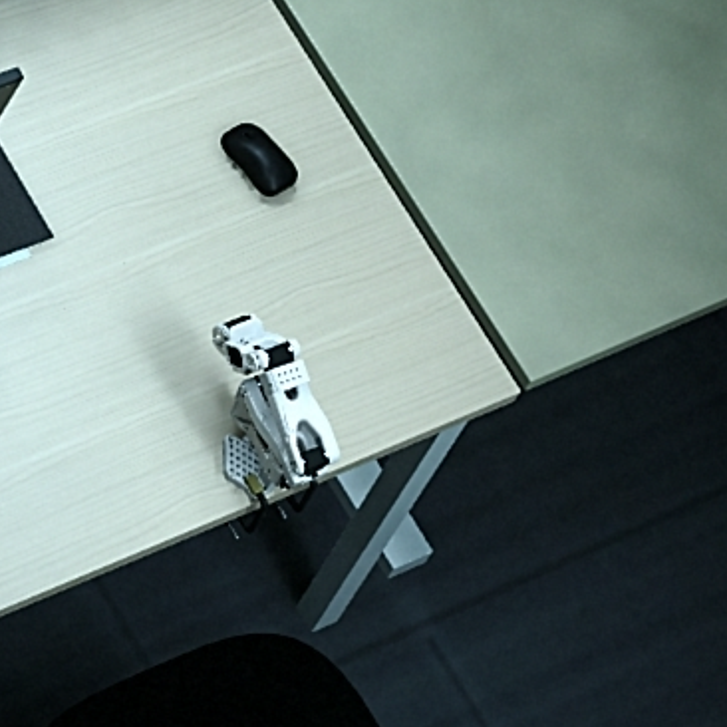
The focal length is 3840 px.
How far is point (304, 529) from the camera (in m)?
5.582
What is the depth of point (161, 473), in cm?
472.1
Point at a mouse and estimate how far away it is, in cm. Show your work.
Position in the image: (281, 173)
Edge pixels: (233, 127), (285, 188)
Apparent span = sqrt((285 - 233)**2 + (188 - 127)**2) = 80 px
Physical span ~ 10.9 cm
Depth = focal length * physical span / apparent span = 3840 * 10.9 / 80 = 523.2 cm
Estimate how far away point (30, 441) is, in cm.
470.6
